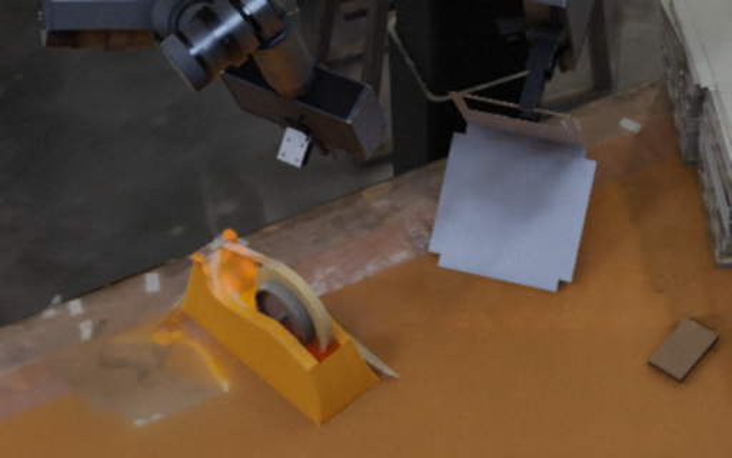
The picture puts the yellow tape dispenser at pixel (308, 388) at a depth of 2.5 m.
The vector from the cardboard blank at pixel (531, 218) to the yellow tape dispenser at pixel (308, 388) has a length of 0.3 m.
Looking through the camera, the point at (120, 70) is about 4.2 m away.
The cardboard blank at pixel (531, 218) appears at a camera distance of 2.6 m.
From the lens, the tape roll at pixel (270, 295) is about 2.5 m away.
